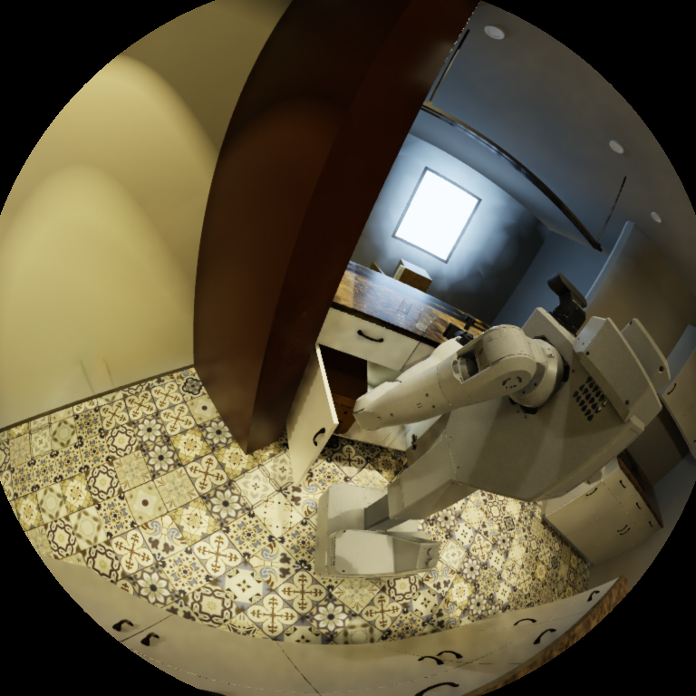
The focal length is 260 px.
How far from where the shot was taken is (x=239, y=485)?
1.187m

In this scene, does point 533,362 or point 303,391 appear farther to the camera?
point 303,391

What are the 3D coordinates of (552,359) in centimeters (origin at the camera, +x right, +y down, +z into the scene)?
(42.4, 2.4, 41.5)

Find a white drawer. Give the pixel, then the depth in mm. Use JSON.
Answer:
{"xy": [345, 337], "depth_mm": 1150}

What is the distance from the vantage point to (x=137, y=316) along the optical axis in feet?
3.538

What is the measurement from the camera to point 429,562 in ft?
2.024

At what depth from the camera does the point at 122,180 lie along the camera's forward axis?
60.9cm

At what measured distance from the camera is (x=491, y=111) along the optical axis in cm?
117.5

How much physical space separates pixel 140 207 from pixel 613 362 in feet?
5.248

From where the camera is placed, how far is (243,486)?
3.911 feet

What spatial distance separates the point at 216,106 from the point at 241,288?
888 millimetres

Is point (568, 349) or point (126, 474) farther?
point (126, 474)

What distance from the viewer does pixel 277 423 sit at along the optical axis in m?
1.337

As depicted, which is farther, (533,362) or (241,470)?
(241,470)

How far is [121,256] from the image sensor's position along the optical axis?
823 mm

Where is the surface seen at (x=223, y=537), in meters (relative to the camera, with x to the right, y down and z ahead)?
(-0.618, 0.942, 0.923)

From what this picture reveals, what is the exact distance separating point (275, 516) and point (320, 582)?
1.444 ft

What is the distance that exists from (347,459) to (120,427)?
148.2 centimetres
